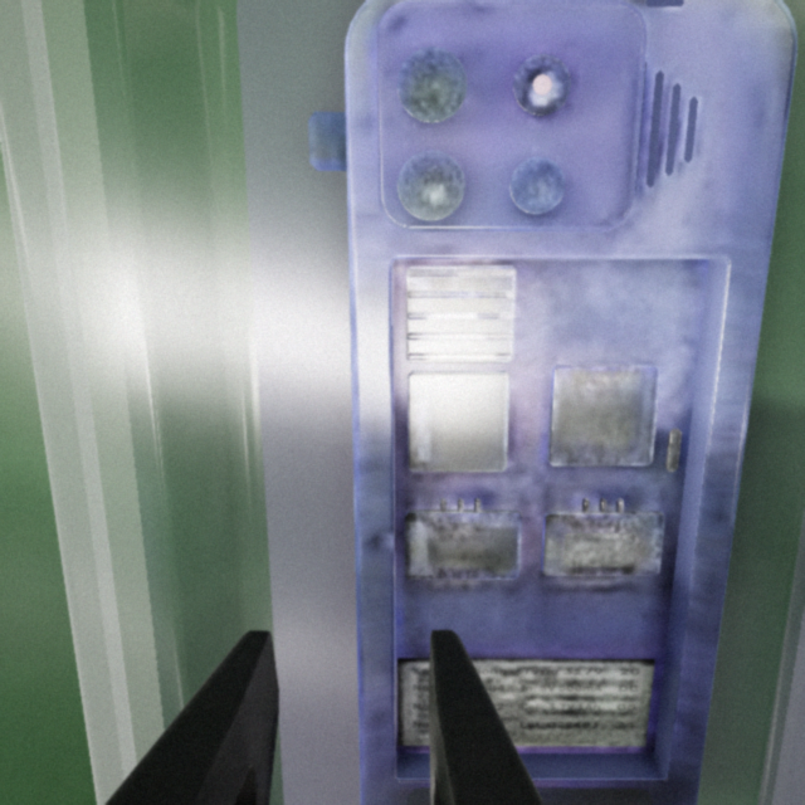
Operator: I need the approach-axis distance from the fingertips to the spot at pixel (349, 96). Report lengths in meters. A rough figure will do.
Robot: 0.03 m.
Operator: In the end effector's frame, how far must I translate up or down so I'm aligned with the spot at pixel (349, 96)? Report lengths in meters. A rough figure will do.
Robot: Up by 0.07 m.
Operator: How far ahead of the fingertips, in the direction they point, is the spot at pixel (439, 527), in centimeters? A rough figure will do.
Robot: 2 cm.
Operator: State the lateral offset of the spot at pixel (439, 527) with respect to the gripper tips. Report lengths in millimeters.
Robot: Right by 12 mm.
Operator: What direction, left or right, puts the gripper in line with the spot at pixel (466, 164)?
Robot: Right.
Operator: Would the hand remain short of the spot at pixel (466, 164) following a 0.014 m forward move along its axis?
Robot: Yes.
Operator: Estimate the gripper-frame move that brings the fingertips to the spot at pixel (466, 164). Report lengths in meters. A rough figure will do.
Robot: Right by 0.01 m, up by 0.06 m and forward by 0.03 m.
